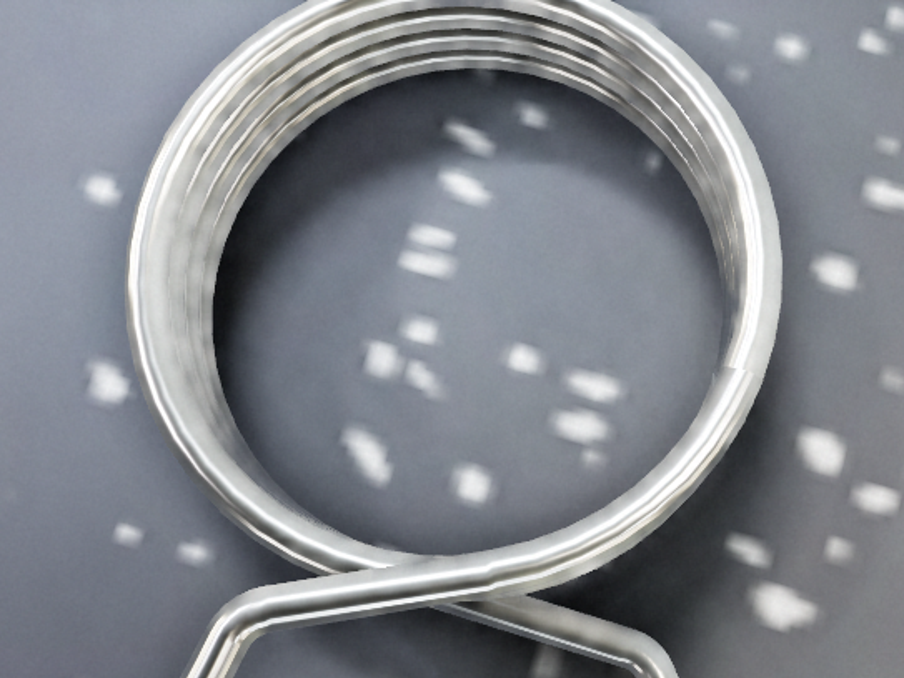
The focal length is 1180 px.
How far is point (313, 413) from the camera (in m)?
0.119
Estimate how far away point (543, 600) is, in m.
0.116
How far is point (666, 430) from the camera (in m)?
0.119
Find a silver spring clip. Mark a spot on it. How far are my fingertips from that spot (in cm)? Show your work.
Where the fingertips would meet: pixel (488, 411), depth ≈ 8.0 cm
Silver spring clip: pixel (183, 180), depth ≈ 10.6 cm
Forward = object depth - fingertip depth = 10.6 - 8.0 = 2.6 cm
Right of the fingertips ≈ -3.0 cm
Down from the fingertips ≈ -2.0 cm
Distance = sqrt(forward^2 + right^2 + down^2) = sqrt(2.6^2 + (-3.0)^2 + (-2.0)^2) = 4.4 cm
